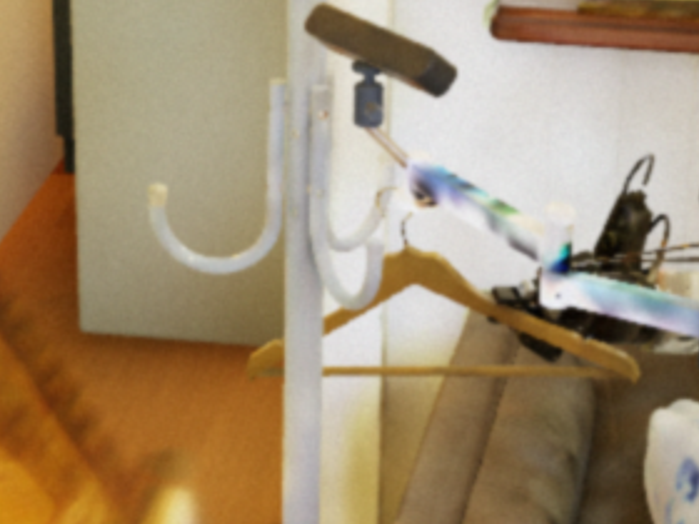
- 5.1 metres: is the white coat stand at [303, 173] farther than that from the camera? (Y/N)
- N
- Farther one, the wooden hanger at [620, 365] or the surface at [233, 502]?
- The surface at [233, 502]
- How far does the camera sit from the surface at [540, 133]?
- Around 3.18 metres
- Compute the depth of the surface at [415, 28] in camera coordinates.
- Around 3.16 metres
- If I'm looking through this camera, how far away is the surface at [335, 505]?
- Around 3.37 metres
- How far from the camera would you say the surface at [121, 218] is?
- Around 4.69 metres
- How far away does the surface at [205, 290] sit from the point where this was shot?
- Around 4.71 metres
